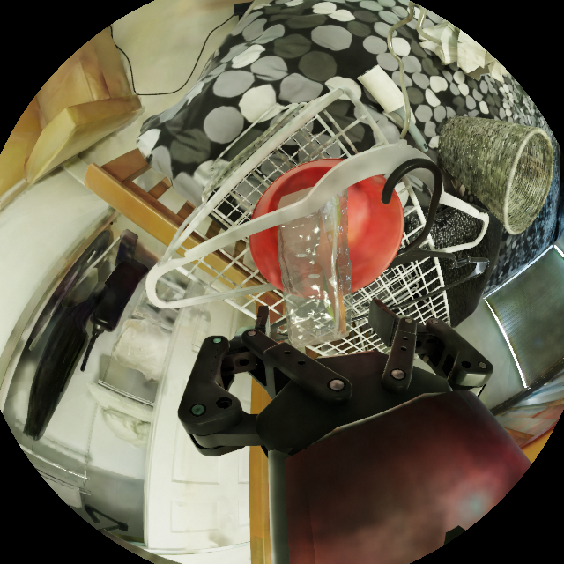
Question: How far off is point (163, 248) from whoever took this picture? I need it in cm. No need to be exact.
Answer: 158 cm

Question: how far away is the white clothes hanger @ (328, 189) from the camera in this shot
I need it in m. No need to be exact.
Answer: 0.12 m

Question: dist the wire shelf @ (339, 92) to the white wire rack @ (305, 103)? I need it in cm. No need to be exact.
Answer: 20 cm

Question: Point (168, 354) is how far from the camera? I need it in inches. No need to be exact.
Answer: 40 in

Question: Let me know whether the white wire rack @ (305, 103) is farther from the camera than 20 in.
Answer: no

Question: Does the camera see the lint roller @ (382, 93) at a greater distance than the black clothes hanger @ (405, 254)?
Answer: yes

